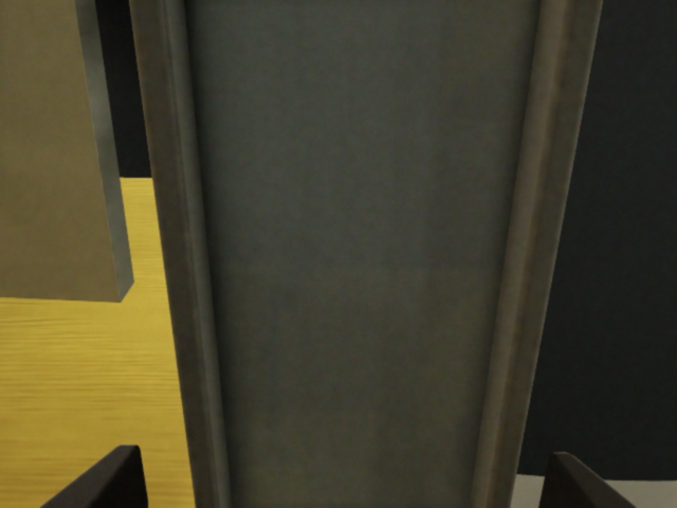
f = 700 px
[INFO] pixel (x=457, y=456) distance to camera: 7.1cm
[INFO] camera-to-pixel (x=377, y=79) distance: 5.3cm
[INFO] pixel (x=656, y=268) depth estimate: 117.5cm
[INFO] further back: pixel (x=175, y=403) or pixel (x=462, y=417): pixel (x=175, y=403)
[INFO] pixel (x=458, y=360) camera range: 6.6cm
